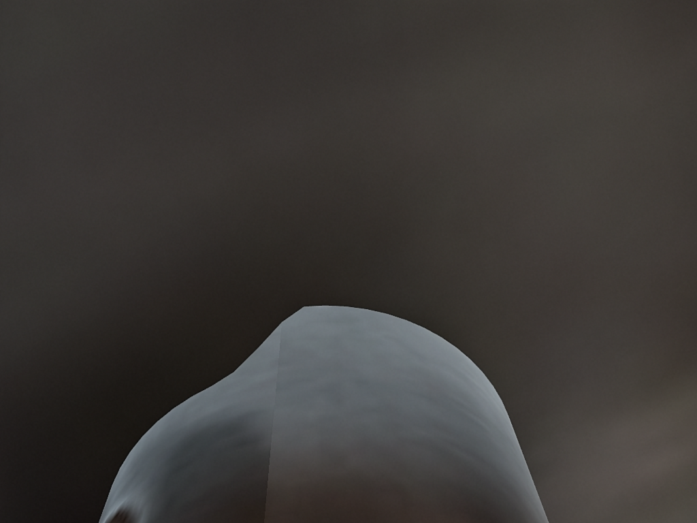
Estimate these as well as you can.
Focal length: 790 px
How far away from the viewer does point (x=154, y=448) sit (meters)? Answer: 0.099
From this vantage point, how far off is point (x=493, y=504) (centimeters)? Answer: 8.7
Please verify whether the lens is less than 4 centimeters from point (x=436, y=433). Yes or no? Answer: no
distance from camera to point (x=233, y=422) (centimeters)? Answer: 9.4
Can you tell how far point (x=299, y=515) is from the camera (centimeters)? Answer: 7.7
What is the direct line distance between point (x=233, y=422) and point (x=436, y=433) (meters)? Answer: 0.024
